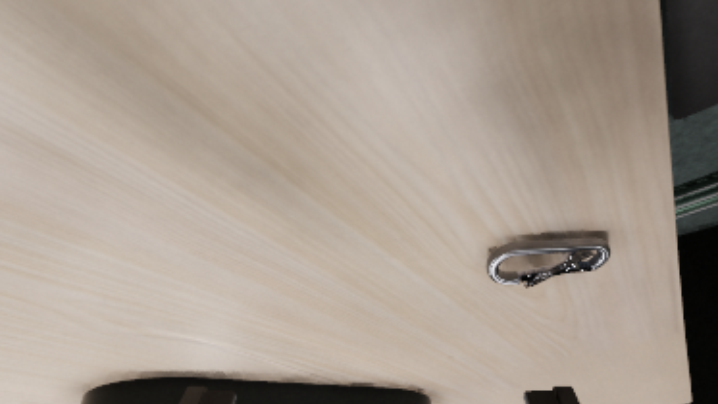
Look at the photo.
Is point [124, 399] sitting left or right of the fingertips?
Looks like left.
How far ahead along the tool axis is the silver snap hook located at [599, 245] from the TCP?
5.9 centimetres.
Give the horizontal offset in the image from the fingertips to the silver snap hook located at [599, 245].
Approximately 8.5 centimetres right.
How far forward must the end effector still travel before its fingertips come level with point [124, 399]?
About 8.8 centimetres, forward only.
